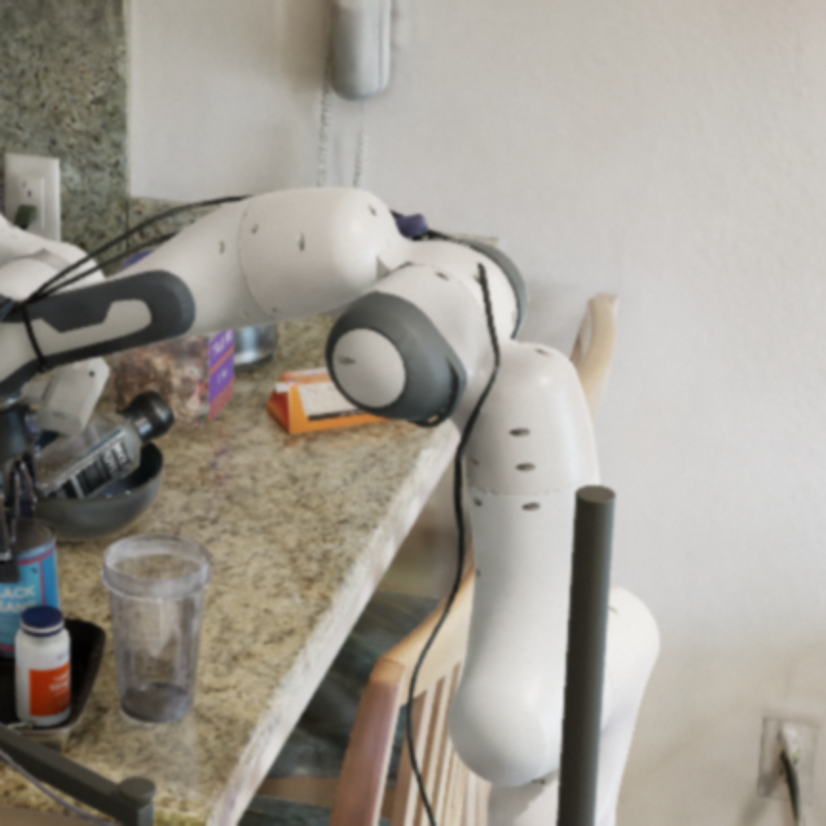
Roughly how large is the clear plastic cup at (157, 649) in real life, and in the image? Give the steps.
Physical span ≈ 17.6 cm
Endpoints: (157, 533), (157, 722)
Span in the image = 722 − 533 = 189 px
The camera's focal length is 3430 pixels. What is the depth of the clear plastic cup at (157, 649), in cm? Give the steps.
Distance = focal length × physical span ÷ span in the image = 3430 × 17.6 ÷ 189 = 319.4 cm
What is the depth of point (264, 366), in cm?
397.6
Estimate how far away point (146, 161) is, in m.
4.17
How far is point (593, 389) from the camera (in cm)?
376.3
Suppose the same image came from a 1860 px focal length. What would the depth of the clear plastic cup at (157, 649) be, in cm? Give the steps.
Distance = focal length × physical span ÷ span in the image = 1860 × 17.6 ÷ 189 = 173.2 cm
